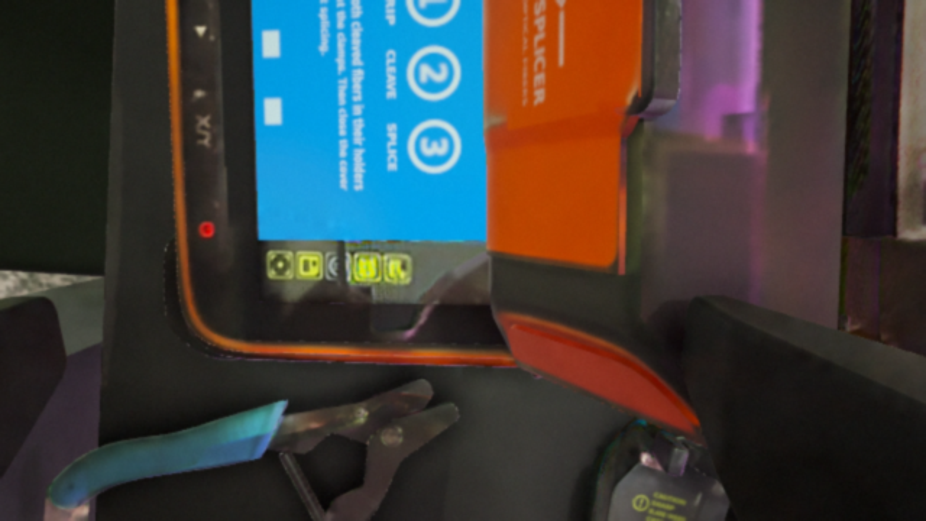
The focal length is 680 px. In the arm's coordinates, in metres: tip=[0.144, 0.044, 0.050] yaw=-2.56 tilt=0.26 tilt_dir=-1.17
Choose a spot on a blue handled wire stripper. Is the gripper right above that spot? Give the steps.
Blue handled wire stripper: pixel (207, 446)
Where the gripper would land: (400, 275)
Offset right in the image ≈ -0.072 m
Offset up in the image ≈ -0.068 m
Image right, in the arm's axes = (cos(yaw), sin(yaw)) = (cos(-2.56), sin(-2.56)) = (-0.836, -0.549)
Image up, in the arm's axes = (-sin(yaw), cos(yaw)) = (0.549, -0.836)
Move = offset right × image right + offset up × image up = -0.072 × (-0.836, -0.549) + (-0.068) × (0.549, -0.836) = (0.023, 0.096) m
Goal = tip + move = (0.144, 0.044) + (0.023, 0.096) = (0.167, 0.140) m
Distance to move = √(0.023² + 0.096²) = 0.099 m
Lined up (within 0.02 m)? 0.099 ≥ 0.02, so no
